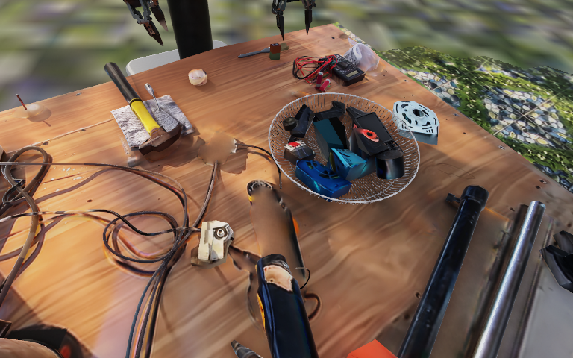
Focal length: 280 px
**Of the two, the hammer at pixel (160, 142) and the black pipe at pixel (444, 280), which one is farther back?**
the hammer

**What is the distance between the camera and the blue plastic cover at pixel (318, 183)? Round it. Say it as you would aloud.**
twenty-three inches

**Determine whether the black casing at pixel (369, 140) is positioned at a distance of less than 20 inches from the camera.**
no

**Please tell me the depth of the steel tube at pixel (506, 303) as seen from the camera. Round it. Say it as you would aloud.**
nineteen inches

